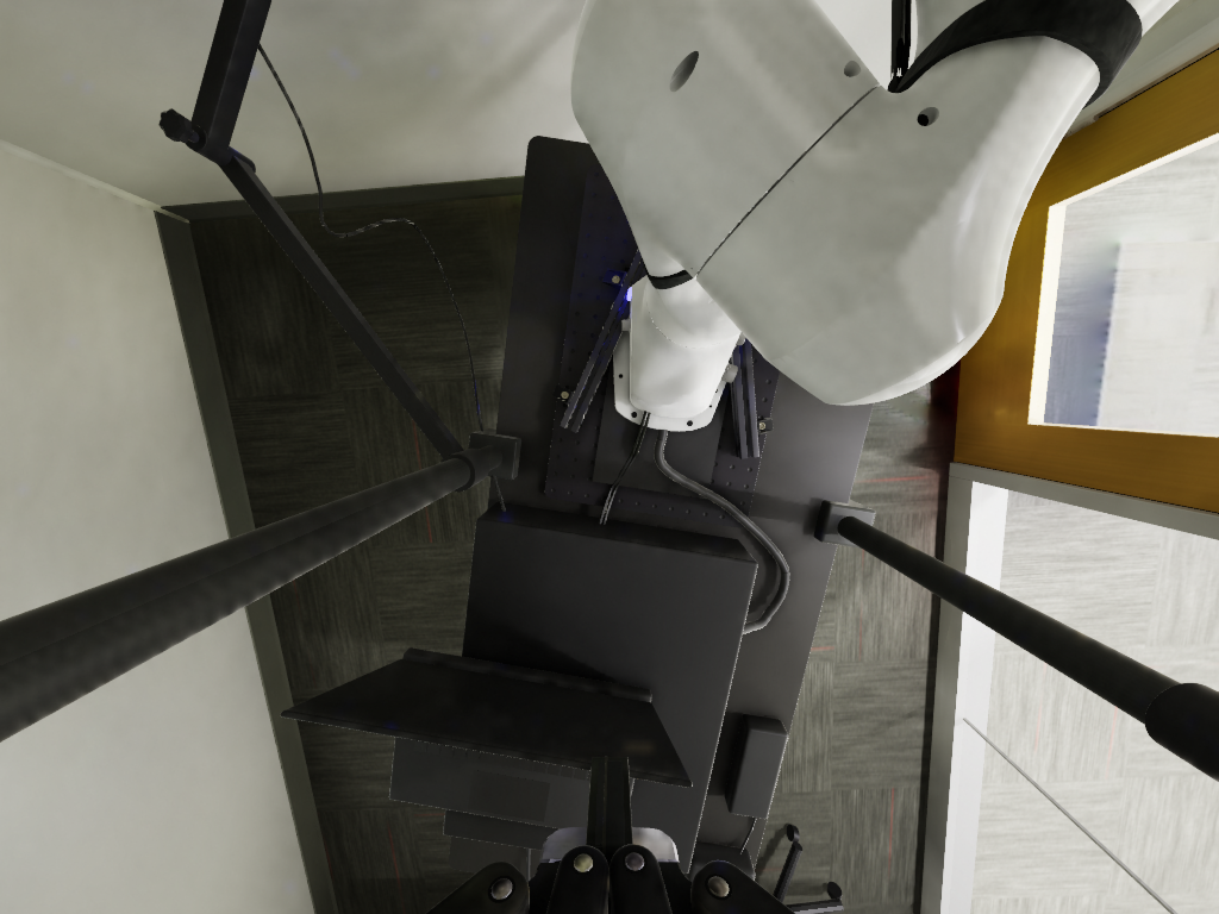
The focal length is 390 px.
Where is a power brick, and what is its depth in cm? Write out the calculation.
Location: (750, 789)
Endpoints: (744, 814), (767, 717)
Span in the image = sqrt((767 - 744)^2 + (814 - 717)^2) = 100 px
Physical span: about 16.1 cm
Distance from the camera = focal length * physical span / span in the image = 390 * 16.1 / 100 = 62.8 cm
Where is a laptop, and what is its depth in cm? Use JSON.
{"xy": [533, 715], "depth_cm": 40.0}
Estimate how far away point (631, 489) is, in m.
0.577
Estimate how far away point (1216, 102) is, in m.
0.784
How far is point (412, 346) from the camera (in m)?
1.427
